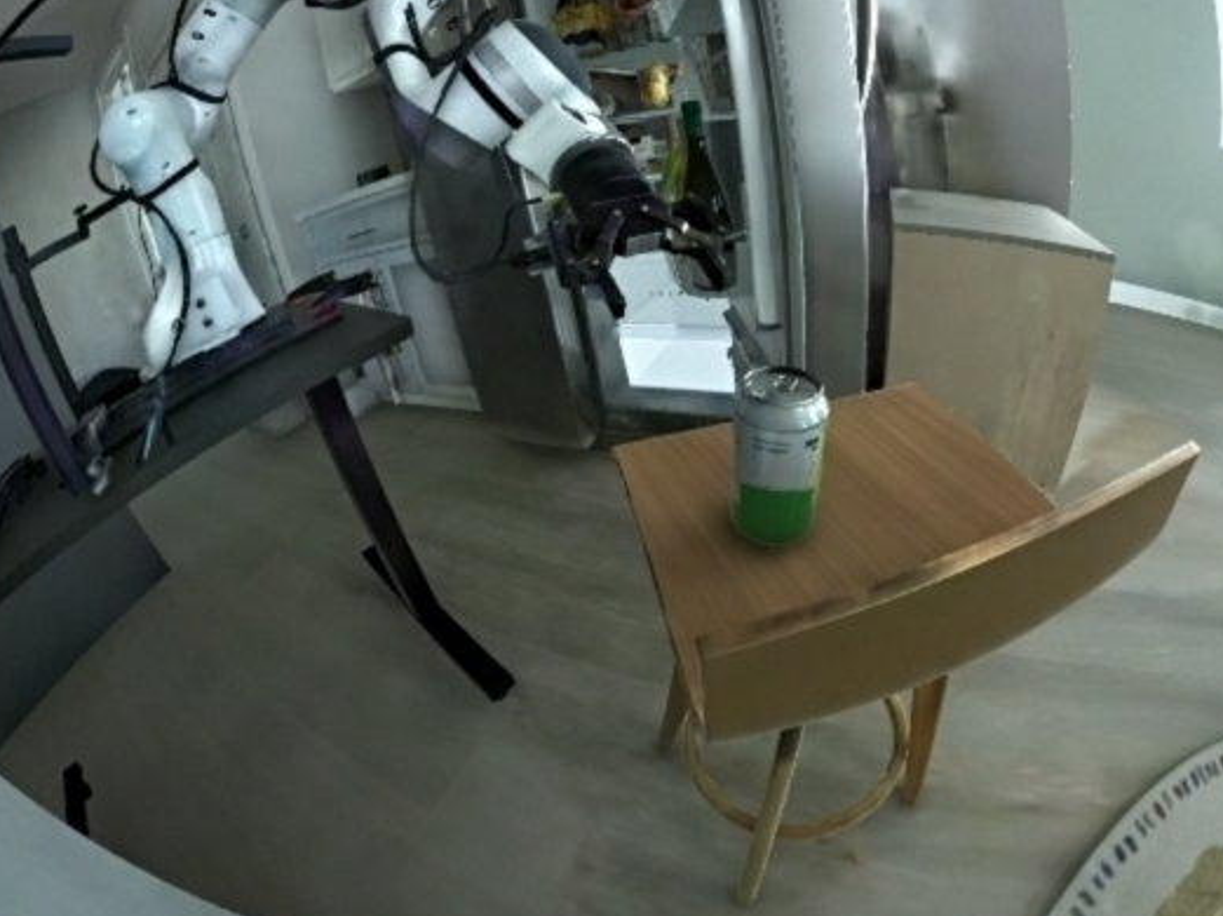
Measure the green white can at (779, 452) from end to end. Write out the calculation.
Physical size ~ 12.8 cm
Edges: (777, 544), (781, 366)
Apparent size = sqrt((781 - 777)**2 + (544 - 366)**2) = 178 px
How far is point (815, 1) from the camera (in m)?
0.449
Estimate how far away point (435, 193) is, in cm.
128.9
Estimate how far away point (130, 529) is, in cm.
132.0
